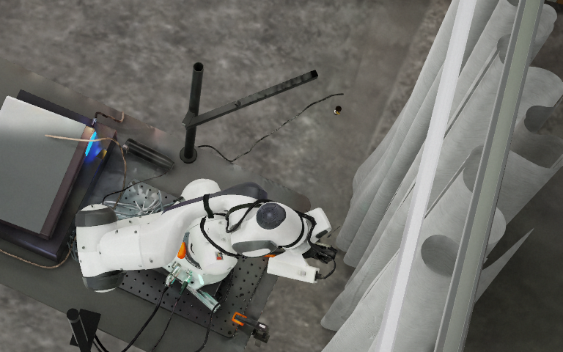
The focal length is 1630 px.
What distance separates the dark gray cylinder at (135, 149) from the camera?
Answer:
about 4.67 meters
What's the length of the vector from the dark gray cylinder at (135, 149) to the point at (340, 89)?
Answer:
about 1.18 meters
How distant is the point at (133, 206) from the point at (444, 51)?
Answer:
about 1.25 meters
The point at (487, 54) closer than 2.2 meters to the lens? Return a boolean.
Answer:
false
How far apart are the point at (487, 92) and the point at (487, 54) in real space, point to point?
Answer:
about 0.16 meters
